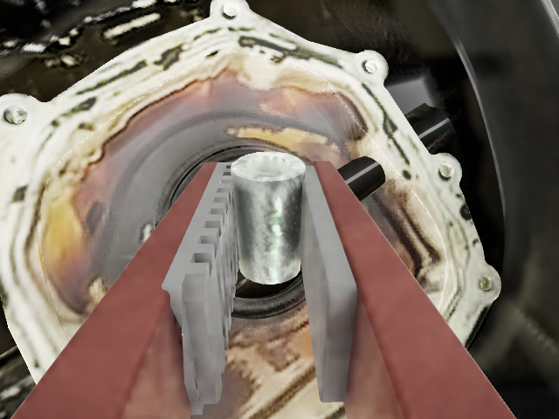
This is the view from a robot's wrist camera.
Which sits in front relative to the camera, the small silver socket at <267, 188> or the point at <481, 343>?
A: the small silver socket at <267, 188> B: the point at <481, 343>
A
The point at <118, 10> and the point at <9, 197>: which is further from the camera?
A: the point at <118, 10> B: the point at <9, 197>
A
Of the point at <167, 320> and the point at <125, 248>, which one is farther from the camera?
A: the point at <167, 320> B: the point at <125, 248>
B
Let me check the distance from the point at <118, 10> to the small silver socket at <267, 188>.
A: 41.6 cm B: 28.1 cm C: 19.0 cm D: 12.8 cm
D
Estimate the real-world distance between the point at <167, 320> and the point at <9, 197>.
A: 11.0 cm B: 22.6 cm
A
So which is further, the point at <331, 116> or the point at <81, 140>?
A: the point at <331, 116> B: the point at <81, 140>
A
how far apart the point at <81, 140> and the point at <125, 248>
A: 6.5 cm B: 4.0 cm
B
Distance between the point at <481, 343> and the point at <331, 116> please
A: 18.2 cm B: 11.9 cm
B
